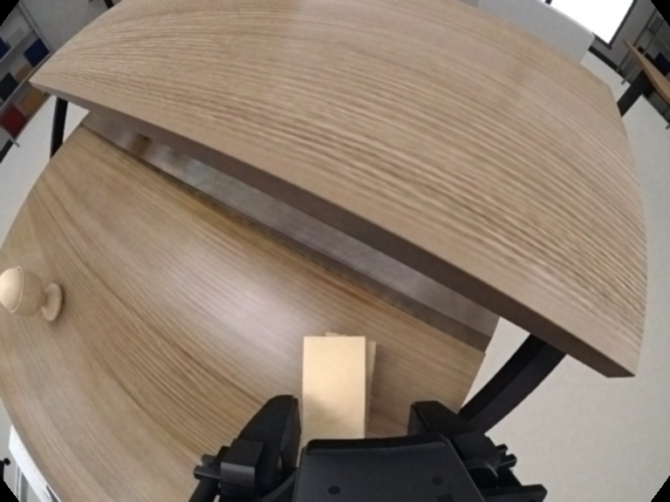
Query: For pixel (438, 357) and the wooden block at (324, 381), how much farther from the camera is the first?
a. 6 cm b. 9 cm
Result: a
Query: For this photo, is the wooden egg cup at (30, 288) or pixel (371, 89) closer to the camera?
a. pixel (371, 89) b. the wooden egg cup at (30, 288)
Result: a
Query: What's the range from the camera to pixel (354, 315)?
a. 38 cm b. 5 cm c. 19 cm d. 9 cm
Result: c
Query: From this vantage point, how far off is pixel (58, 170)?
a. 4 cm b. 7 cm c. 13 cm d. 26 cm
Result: d
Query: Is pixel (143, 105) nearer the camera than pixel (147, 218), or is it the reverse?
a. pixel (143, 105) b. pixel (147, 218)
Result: a
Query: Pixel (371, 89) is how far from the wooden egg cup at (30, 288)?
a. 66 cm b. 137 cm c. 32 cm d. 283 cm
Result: c
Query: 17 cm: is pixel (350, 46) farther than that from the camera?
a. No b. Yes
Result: a
